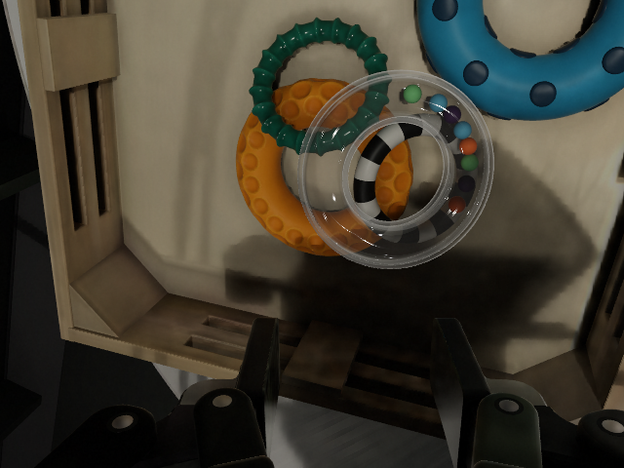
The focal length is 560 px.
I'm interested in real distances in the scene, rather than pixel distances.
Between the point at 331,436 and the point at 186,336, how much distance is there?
0.391 feet

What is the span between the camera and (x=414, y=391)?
0.926ft

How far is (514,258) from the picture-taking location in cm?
27.4

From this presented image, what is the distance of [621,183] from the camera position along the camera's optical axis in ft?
0.809

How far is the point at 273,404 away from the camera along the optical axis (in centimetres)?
14.3

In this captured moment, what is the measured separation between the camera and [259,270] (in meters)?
0.321

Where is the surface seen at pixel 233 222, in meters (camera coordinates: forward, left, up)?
(0.314, 0.043, 0.006)

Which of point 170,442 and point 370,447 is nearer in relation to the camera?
point 170,442

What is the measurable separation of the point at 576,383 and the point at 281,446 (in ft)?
0.645

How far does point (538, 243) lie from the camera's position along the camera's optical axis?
268 mm

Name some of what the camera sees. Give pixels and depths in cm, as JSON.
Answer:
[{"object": "green ring", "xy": [281, 45], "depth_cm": 25.1}]

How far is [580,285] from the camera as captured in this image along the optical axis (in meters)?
0.270

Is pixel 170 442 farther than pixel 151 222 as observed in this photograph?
No

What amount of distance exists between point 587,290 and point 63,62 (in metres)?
0.267

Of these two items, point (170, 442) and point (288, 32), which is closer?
point (170, 442)

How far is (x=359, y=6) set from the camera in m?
0.250

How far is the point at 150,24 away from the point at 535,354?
25.9cm

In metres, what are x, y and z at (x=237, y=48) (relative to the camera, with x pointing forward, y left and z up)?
(0.274, 0.036, 0.090)
